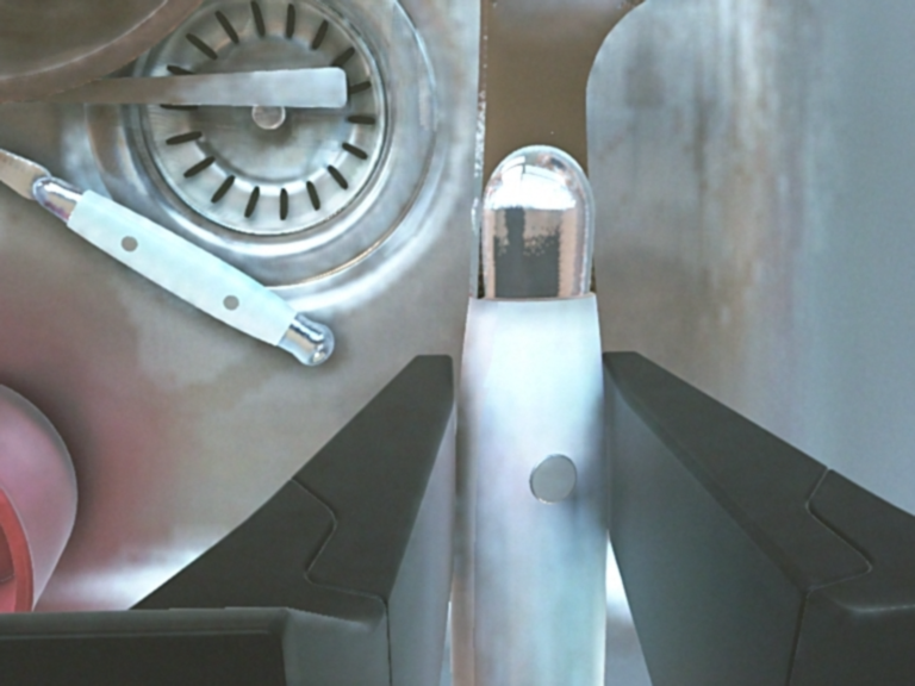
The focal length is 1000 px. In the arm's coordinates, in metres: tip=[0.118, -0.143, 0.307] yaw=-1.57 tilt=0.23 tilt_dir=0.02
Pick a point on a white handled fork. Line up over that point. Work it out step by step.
White handled fork: at (193, 286)
Where the gripper would land: (463, 199)
Gap right in the picture ≈ -0.085 m
Gap up in the picture ≈ -0.024 m
Picture right, in the arm's axes = (cos(yaw), sin(yaw)) = (cos(-1.57), sin(-1.57)) = (0.001, -1.000)
Picture up, in the arm's axes = (-sin(yaw), cos(yaw)) = (1.000, 0.001)
Move = gap right × picture right + gap up × picture up = -0.085 × (0.001, -1.000) + (-0.024) × (1.000, 0.001) = (-0.024, 0.085) m
Target = tip + move = (0.118, -0.143) + (-0.024, 0.085) = (0.094, -0.058) m
Length of the move = √((-0.024)² + 0.085²) = 0.088 m
Lined up before moving (within 0.02 m)? 0.088 ≥ 0.02, so no
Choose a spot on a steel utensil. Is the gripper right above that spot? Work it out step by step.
Steel utensil: at (180, 88)
Where the gripper would land: (463, 199)
Gap right in the picture ≈ -0.090 m
Gap up in the picture ≈ 0.036 m
Picture right, in the arm's axes = (cos(yaw), sin(yaw)) = (cos(-1.57), sin(-1.57)) = (0.001, -1.000)
Picture up, in the arm's axes = (-sin(yaw), cos(yaw)) = (1.000, 0.001)
Move = gap right × picture right + gap up × picture up = -0.090 × (0.001, -1.000) + 0.036 × (1.000, 0.001) = (0.036, 0.090) m
Target = tip + move = (0.118, -0.143) + (0.036, 0.090) = (0.154, -0.053) m
Length of the move = √(0.036² + 0.090²) = 0.097 m
Lined up (within 0.02 m)? 0.097 ≥ 0.02, so no
